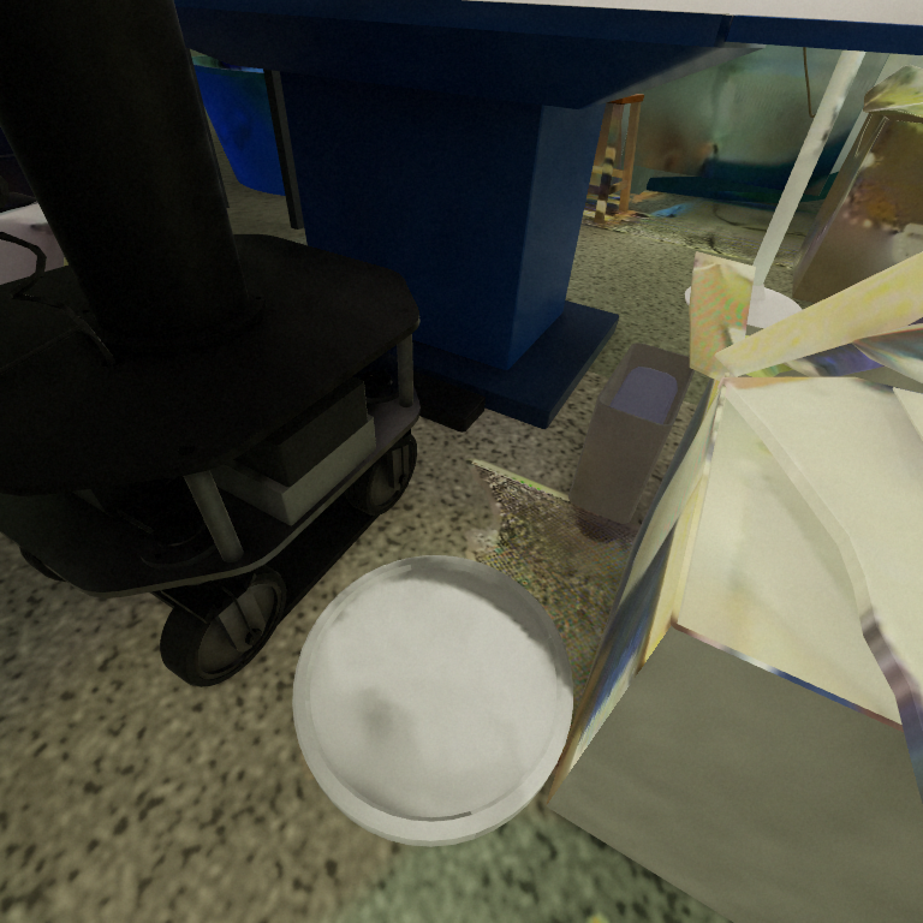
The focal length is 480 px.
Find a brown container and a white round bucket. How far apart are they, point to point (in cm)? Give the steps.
Brown container: pixel (632, 439), depth ≈ 76.3 cm
White round bucket: pixel (453, 668), depth ≈ 49.2 cm
Difference in the image plane ≈ 37.6 cm
Depth difference = 76.3 - 49.2 = 27.1 cm
Distance = sqrt(difference in the image plane^2 + depth difference^2) = sqrt(37.6^2 + 27.1^2) = 46.3 cm
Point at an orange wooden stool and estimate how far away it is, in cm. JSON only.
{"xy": [608, 164], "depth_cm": 213.1}
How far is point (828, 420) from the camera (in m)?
0.41
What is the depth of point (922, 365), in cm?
39.3
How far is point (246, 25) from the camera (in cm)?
76.0
